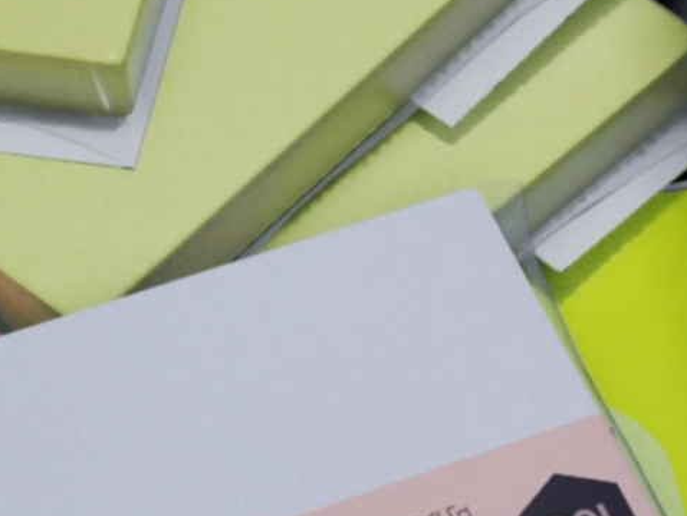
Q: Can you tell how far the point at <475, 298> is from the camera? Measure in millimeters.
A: 493 millimetres
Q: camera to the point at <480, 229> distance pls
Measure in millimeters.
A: 498 millimetres
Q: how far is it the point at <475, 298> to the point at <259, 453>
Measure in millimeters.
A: 29 millimetres
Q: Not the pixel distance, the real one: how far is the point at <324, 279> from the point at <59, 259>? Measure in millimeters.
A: 27 millimetres
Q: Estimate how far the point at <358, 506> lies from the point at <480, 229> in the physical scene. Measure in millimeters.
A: 35 millimetres
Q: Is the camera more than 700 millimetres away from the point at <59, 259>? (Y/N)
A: N
